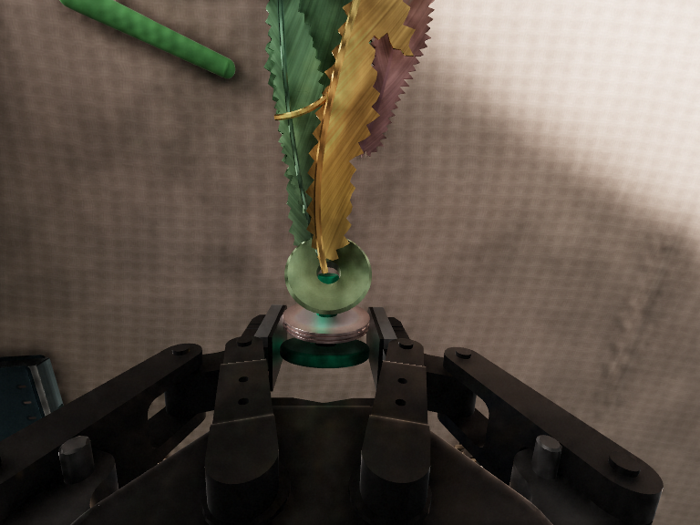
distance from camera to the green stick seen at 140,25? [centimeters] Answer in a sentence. The estimated depth of the green stick seen at 140,25 from the camera is 17.4cm.
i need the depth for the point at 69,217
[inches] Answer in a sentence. Looking through the camera, the point at 69,217 is about 8.1in away.
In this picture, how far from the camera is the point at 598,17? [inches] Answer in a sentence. The distance from the camera to the point at 598,17 is 7.4in.
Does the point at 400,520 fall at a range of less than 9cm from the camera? Yes
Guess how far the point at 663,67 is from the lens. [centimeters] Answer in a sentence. The point at 663,67 sits 19.6cm from the camera.
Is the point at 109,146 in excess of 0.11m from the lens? Yes
